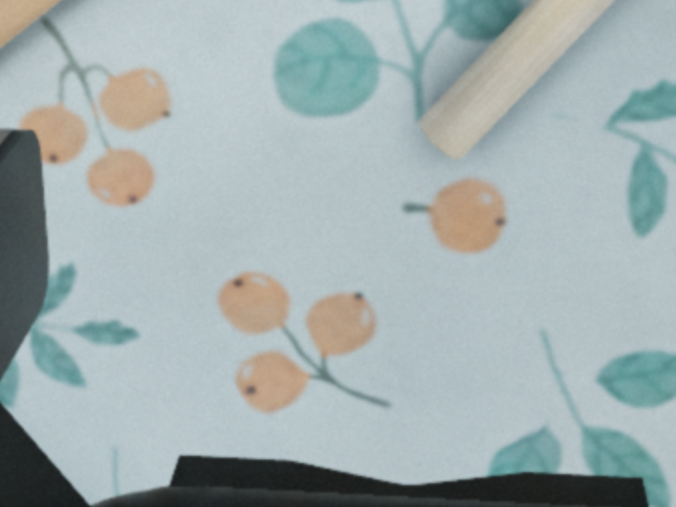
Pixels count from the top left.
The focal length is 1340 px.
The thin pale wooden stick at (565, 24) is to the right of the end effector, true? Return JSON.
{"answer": true}
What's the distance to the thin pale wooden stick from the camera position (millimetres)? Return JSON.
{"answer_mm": 379}
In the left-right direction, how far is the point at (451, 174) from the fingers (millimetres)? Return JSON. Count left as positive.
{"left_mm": -7}
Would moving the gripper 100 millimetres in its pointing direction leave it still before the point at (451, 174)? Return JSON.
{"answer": true}
